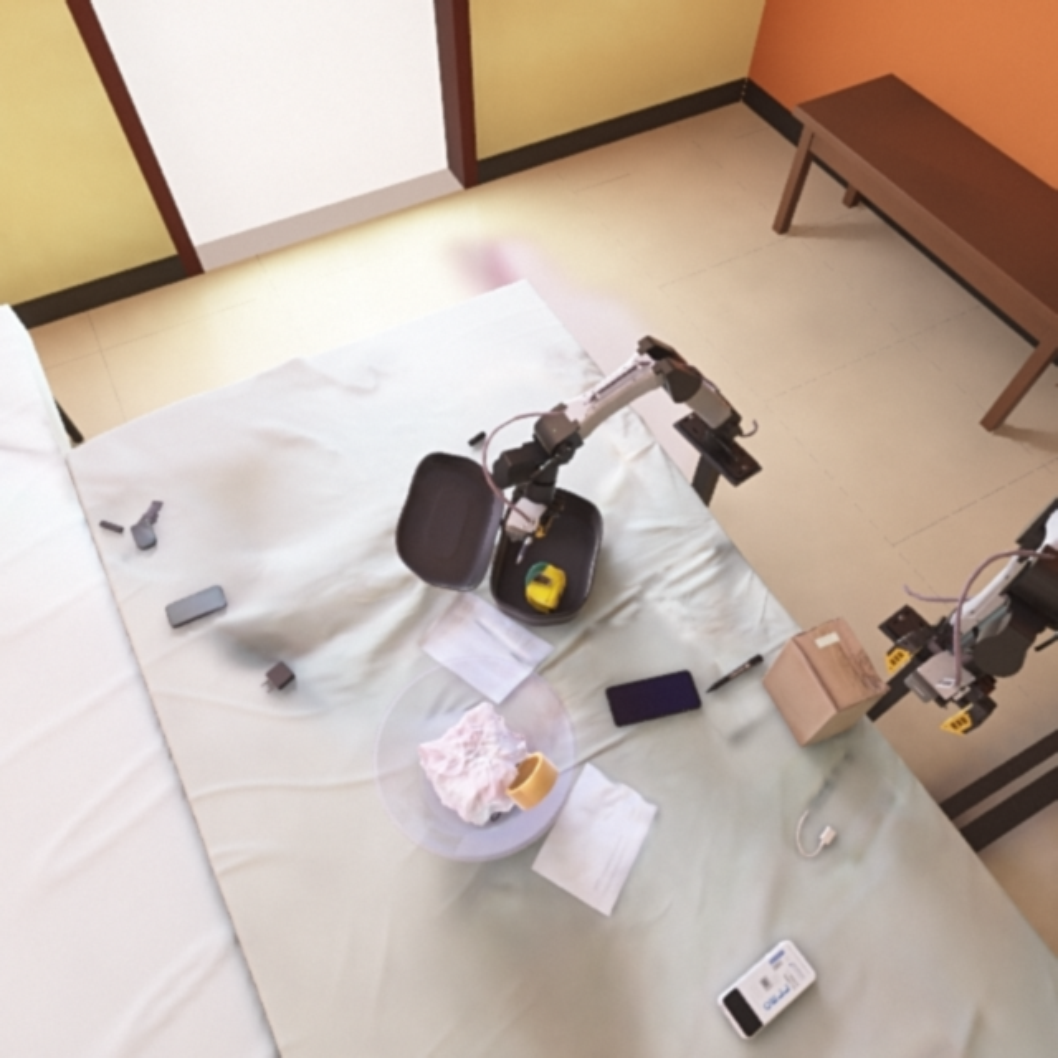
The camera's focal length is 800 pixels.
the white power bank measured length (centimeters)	15
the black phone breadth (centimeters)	8
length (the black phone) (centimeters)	17
